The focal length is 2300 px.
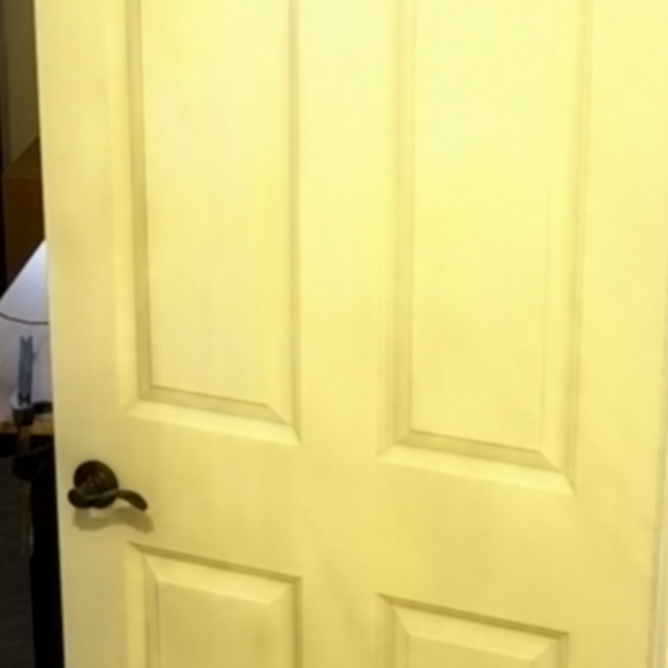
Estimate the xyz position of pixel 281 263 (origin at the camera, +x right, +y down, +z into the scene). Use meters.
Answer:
(-0.061, -0.083, 2.710)

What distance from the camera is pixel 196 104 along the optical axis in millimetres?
2688

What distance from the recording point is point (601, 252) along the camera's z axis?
2518 mm

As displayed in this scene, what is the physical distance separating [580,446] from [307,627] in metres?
0.46

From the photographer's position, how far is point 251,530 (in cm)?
283.2

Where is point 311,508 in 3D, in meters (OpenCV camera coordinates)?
(-0.027, 0.212, 2.783)

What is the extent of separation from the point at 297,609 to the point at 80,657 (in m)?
0.34

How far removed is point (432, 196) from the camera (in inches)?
101.89

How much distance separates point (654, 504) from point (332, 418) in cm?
40.2

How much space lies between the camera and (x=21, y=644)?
14.691 ft

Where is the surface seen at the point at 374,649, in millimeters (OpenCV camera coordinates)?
(50, 386, 2803)

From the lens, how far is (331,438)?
2741mm

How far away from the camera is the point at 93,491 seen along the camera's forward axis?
289.1 cm

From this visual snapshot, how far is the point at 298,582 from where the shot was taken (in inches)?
111.41

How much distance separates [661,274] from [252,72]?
1.728 ft

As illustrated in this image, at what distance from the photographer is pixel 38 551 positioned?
3570 mm
